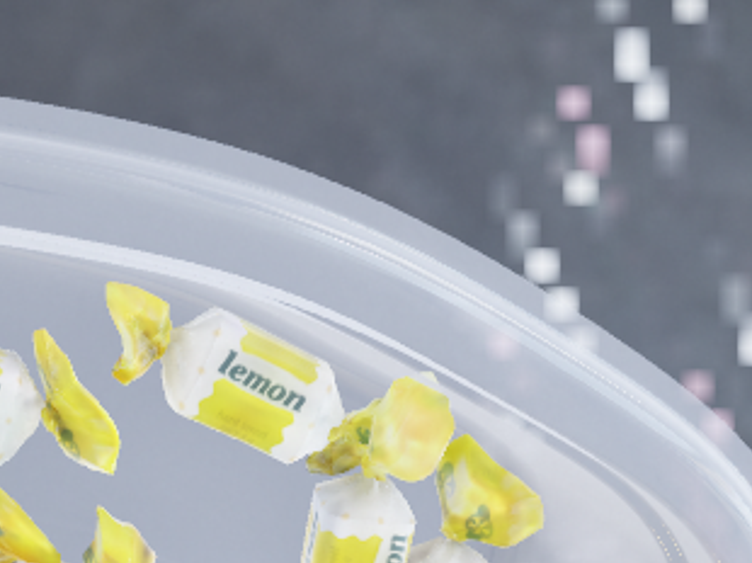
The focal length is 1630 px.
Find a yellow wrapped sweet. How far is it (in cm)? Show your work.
Position in the image: (221, 370)
Edges: (111, 316), (368, 445)
Size in pixels = √((368 − 111)² + (445 − 316)²) = 288 px
Physical size ≈ 4.1 cm
Depth = focal length × physical size ÷ size in pixels = 1630 × 4.1 ÷ 288 = 23.2 cm
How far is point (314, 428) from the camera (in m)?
0.228
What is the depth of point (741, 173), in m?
0.244
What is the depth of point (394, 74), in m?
0.228
